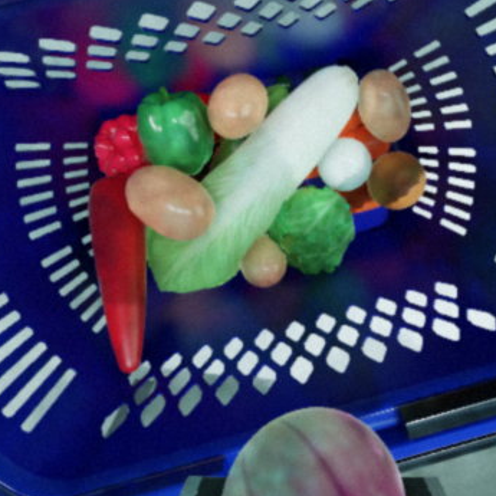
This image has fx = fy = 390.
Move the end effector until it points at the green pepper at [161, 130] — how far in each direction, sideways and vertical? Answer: 13.5 centimeters left / 16.5 centimeters up.
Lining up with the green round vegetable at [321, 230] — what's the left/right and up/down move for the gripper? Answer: 1.5 centimeters right / 6.9 centimeters up.
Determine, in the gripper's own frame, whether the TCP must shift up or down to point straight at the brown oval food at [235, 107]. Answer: Up.
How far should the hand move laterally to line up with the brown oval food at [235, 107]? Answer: 6.8 centimeters left.
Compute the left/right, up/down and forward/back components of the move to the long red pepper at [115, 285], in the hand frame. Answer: 17.1 centimeters left / 2.4 centimeters up / 21.6 centimeters forward.
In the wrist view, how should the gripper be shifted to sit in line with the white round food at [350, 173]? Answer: 4.7 centimeters right / 12.9 centimeters up.
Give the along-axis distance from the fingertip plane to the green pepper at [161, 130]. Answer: About 24.0 centimeters.
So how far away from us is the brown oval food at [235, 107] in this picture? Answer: About 36.7 centimeters.
